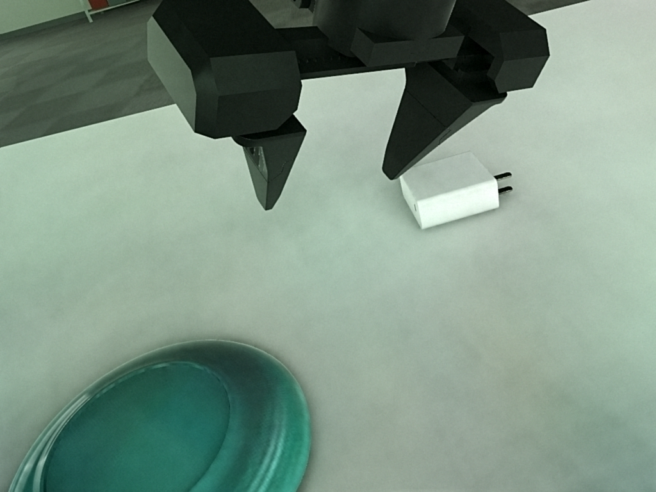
what depth is the white charger near column 448, row 176 at
A. 2.0 inches
B. 8.4 inches
C. 4.1 inches
D. 17.2 inches
D. 17.2 inches
Which has more distance from the camera: the spot at pixel column 130, row 362 or the spot at pixel column 430, row 170?
A. the spot at pixel column 430, row 170
B. the spot at pixel column 130, row 362
A. the spot at pixel column 430, row 170
quick check: the spot at pixel column 49, row 362 or the spot at pixel column 416, row 388 closer to cam?
A. the spot at pixel column 49, row 362
B. the spot at pixel column 416, row 388
B. the spot at pixel column 416, row 388
How far off is the spot at pixel column 410, row 135 from whoever took this picture?
A. 12.1 inches
B. 8.6 inches
A. 12.1 inches
